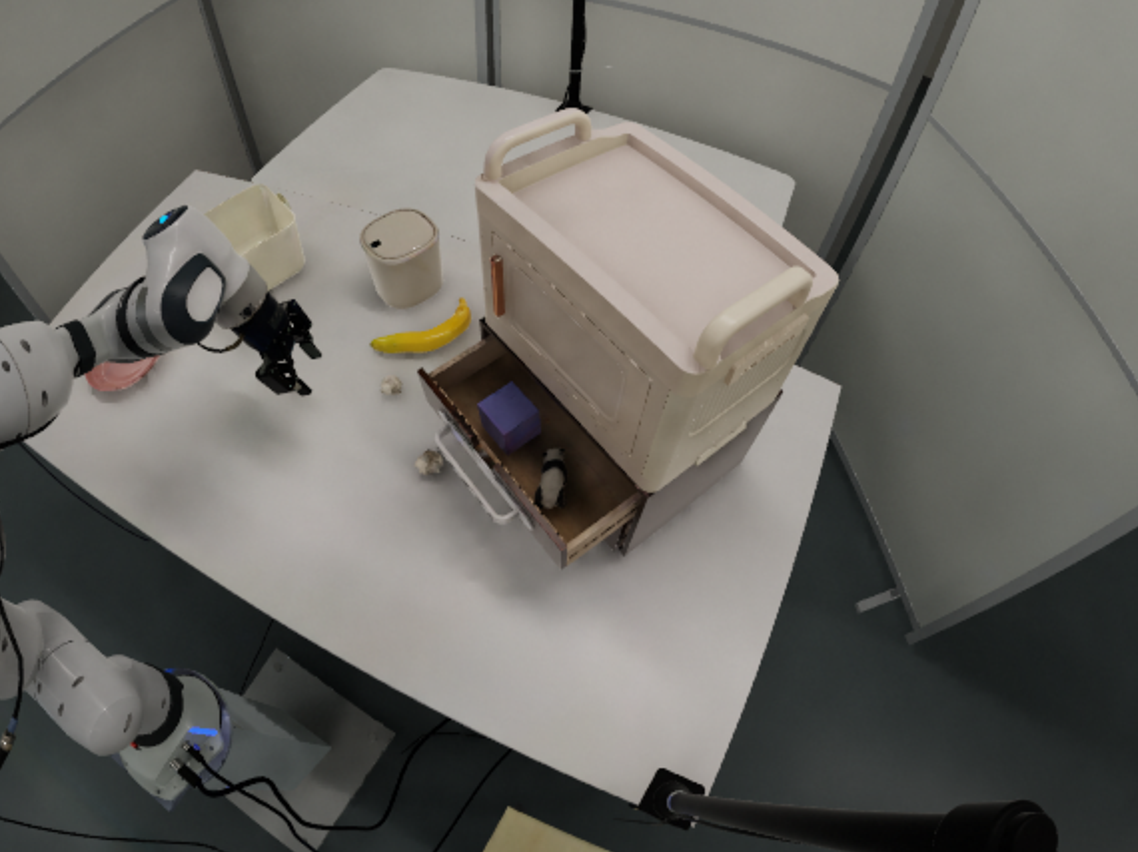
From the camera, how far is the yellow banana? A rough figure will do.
Approximately 109 centimetres

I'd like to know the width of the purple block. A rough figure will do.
Approximately 7 centimetres

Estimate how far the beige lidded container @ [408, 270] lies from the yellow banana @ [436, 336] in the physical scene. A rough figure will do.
Approximately 13 centimetres

